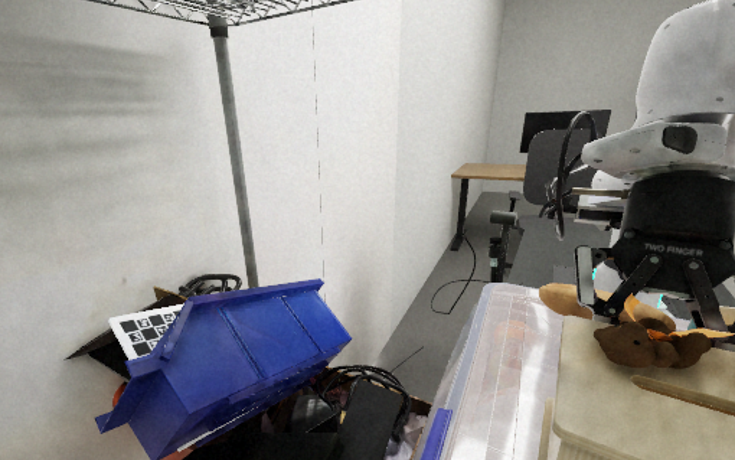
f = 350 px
* **extra depth of point (x=397, y=59) over the blue bin at (x=270, y=346):** 1.189 m
* **distance camera to the dark brown lumpy toy at (x=643, y=335):** 0.282 m
* **direct distance the blue bin at (x=270, y=346)–the dark brown lumpy toy at (x=643, y=335):** 0.369 m
* **point (x=352, y=289) z distance from camera:** 1.501 m
